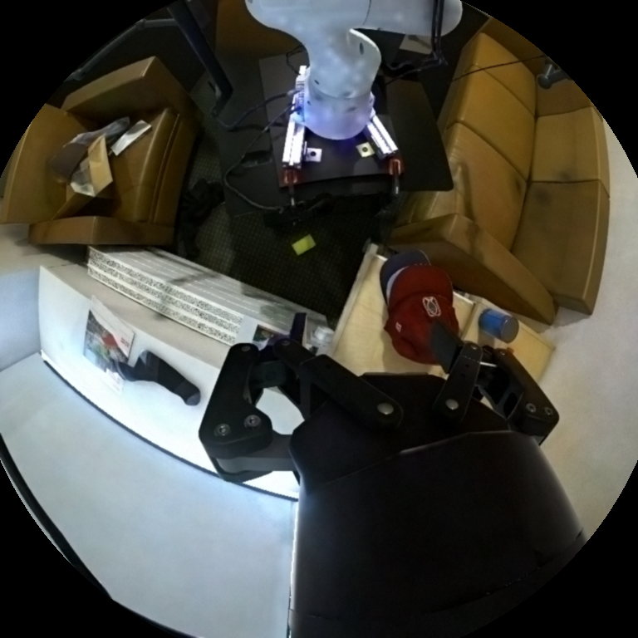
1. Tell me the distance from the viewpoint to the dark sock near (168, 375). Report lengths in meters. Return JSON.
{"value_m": 0.563}
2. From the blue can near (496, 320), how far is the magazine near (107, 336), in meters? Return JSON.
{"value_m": 1.149}
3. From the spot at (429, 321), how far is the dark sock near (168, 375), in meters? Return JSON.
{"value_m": 0.691}
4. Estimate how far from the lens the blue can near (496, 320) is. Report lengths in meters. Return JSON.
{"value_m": 0.539}
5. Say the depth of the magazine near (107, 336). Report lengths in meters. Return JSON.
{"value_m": 0.543}
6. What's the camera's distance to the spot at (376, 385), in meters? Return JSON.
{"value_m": 0.089}
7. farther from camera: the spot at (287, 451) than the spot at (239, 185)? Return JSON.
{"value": false}
